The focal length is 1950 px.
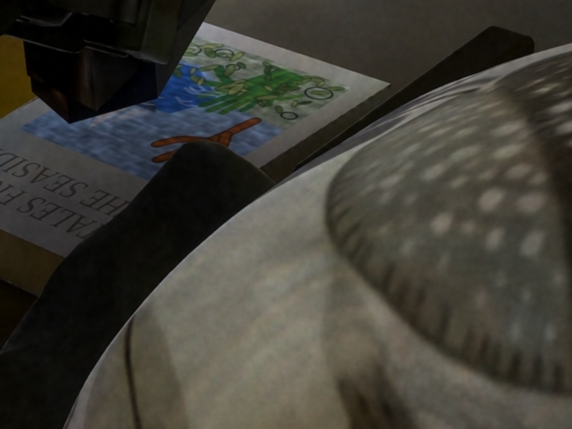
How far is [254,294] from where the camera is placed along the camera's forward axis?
1.499 ft

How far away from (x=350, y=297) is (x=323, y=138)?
444 millimetres

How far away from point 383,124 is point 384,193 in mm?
99

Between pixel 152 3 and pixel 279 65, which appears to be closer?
pixel 152 3

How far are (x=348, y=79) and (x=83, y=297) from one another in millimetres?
262

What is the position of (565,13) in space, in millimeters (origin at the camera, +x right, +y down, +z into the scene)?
(148, -106, 1031)

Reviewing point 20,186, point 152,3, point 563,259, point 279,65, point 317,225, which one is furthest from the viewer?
point 279,65

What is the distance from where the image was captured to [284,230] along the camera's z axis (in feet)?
1.51

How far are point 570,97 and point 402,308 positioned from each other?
0.07m

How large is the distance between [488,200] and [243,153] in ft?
1.44

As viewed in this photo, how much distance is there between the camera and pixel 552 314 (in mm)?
400

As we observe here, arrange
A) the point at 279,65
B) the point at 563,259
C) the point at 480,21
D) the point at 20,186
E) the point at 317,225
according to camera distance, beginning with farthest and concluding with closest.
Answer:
the point at 480,21 > the point at 279,65 > the point at 20,186 > the point at 317,225 > the point at 563,259

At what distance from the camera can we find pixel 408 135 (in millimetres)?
482

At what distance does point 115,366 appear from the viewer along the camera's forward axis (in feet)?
1.62

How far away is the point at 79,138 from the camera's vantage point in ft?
2.87

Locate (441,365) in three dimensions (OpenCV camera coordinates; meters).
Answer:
(0.034, 0.033, 0.420)

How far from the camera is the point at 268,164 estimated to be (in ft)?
2.79

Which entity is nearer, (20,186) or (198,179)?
(198,179)

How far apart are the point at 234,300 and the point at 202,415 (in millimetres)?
28

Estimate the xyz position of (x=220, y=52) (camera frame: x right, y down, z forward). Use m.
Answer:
(-0.032, -0.078, 0.942)

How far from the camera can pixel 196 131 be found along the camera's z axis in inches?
34.48

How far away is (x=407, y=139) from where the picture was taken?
476 millimetres

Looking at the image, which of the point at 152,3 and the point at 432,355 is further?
the point at 152,3
